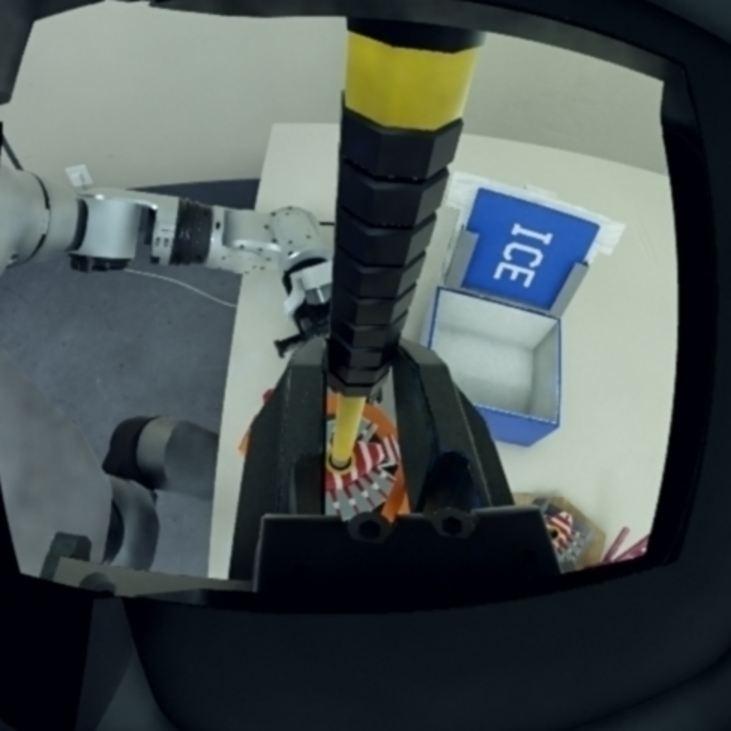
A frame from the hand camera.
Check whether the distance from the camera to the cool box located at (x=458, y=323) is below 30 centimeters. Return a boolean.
False
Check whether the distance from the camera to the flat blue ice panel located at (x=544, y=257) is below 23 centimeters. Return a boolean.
False
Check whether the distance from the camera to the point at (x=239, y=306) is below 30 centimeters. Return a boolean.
False
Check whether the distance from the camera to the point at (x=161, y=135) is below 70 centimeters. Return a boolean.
False
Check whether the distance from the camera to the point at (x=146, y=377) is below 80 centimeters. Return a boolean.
False
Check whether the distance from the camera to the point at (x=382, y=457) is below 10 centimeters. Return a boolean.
False
